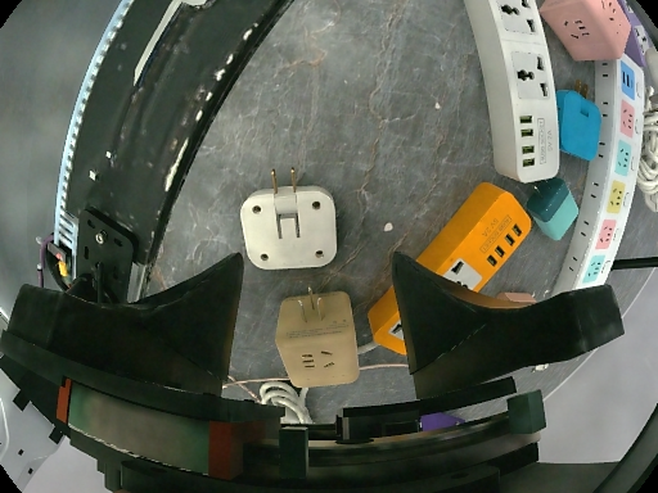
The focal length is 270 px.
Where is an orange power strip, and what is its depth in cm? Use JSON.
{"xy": [472, 263], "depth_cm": 18.5}
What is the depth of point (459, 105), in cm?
16.3
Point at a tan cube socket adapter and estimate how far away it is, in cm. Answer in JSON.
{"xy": [325, 351], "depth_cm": 17.9}
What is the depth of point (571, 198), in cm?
16.8
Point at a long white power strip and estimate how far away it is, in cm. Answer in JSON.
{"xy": [613, 168], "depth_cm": 15.0}
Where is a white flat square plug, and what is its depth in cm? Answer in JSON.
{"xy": [301, 240], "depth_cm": 18.8}
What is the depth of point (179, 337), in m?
0.076
